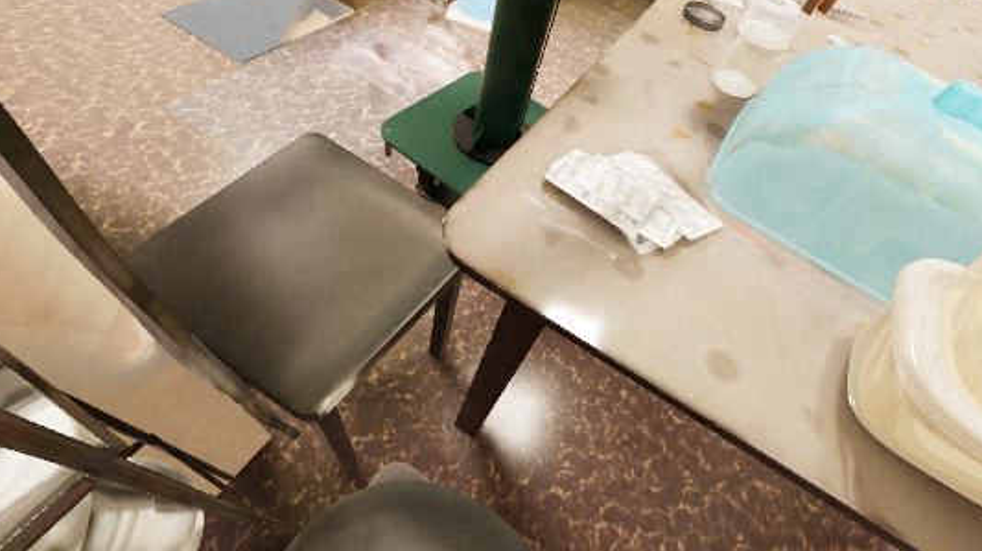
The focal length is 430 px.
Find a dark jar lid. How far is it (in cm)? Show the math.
Position in the image: (715, 19)
Endpoints: (683, 6), (724, 26)
Size in pixels = sqrt((724 - 683)**2 + (26 - 6)**2) = 46 px
Real size ~ 7.4 cm
Distance = focal length * real size / size in pixels = 430 * 7.4 / 46 = 69.2 cm
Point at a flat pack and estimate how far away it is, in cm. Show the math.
Position in the image: (605, 181)
Endpoints: (571, 162), (651, 208)
Size in pixels = sqrt((651 - 571)**2 + (208 - 162)**2) = 92 px
Real size ~ 9.8 cm
Distance = focal length * real size / size in pixels = 430 * 9.8 / 92 = 45.8 cm
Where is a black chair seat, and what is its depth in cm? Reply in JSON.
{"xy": [292, 284], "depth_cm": 64.4}
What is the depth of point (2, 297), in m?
0.35
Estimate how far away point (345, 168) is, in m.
0.78
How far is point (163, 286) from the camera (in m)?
0.61
